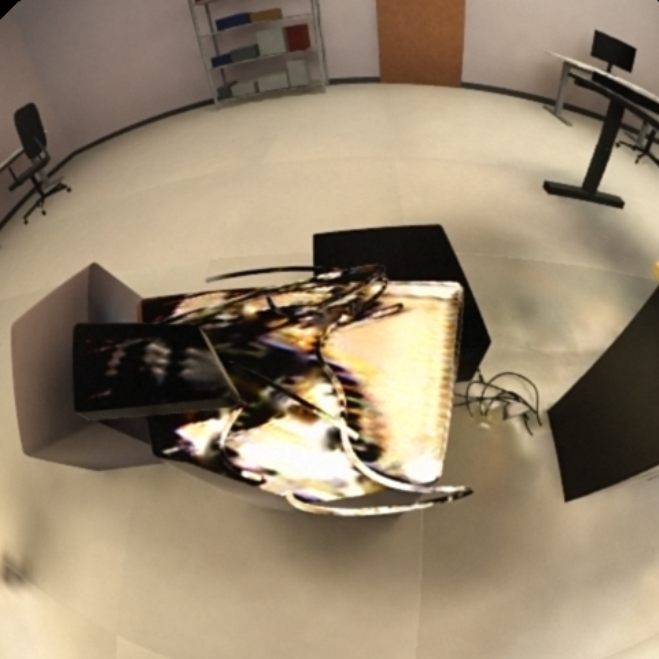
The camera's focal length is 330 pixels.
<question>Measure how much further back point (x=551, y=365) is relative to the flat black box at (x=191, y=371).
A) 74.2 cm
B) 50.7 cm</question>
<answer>B</answer>
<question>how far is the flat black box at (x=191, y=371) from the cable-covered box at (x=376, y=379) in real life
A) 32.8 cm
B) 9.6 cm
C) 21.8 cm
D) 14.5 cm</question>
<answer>C</answer>
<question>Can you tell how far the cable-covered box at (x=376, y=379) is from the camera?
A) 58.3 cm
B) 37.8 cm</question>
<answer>B</answer>
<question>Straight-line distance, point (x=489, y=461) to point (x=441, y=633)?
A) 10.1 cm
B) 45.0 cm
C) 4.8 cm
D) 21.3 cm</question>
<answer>B</answer>
